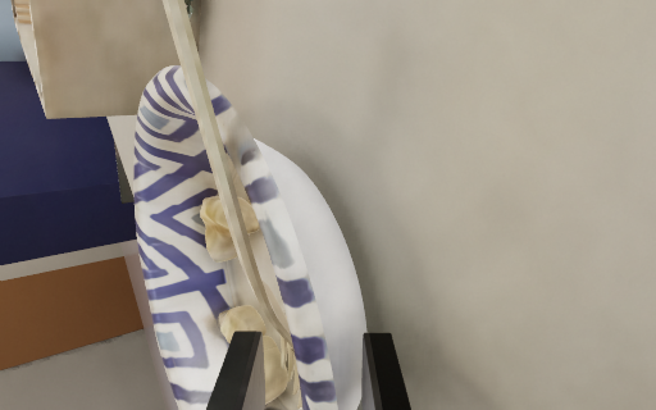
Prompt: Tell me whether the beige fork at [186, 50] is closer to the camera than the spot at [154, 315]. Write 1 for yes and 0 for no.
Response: 1

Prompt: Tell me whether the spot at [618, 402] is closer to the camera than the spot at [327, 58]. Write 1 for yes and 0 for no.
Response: 1

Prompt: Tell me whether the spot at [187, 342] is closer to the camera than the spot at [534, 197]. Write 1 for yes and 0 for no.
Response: 0

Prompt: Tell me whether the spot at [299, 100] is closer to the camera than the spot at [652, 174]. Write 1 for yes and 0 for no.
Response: 0

